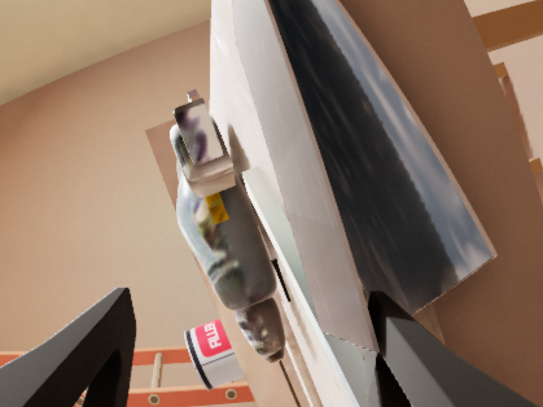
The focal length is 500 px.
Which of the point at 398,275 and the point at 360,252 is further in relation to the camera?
the point at 360,252

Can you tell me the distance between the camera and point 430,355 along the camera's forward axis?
79 mm

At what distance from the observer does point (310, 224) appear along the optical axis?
0.469 feet

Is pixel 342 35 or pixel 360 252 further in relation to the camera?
pixel 360 252

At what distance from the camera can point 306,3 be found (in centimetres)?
11.1

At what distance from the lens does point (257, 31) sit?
5.51 inches

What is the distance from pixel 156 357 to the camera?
173.7 centimetres

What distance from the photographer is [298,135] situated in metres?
0.121

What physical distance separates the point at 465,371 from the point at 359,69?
6.2 centimetres

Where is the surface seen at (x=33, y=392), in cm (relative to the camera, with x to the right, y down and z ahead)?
(-3.5, 2.8, 6.3)

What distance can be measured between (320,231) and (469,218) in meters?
0.054

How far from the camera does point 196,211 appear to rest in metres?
0.463

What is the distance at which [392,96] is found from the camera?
0.292 feet

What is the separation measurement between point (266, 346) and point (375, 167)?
38.0 cm

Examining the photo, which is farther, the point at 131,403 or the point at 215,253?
the point at 131,403

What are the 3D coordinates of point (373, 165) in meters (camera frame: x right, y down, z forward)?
(0.024, -0.009, 0.113)

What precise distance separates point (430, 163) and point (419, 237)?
0.023 meters
